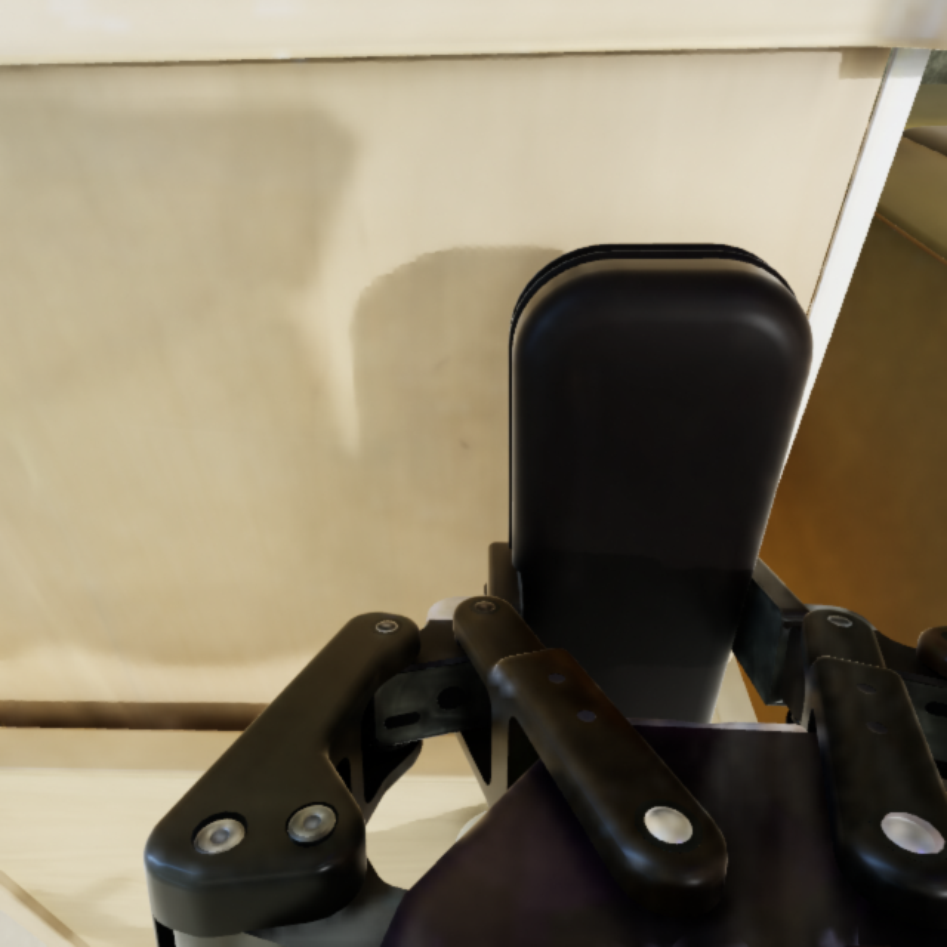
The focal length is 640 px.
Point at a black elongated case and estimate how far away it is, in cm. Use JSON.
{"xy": [675, 400], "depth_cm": 11.5}
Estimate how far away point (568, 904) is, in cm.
6.5
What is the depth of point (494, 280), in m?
0.173
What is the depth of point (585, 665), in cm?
15.3
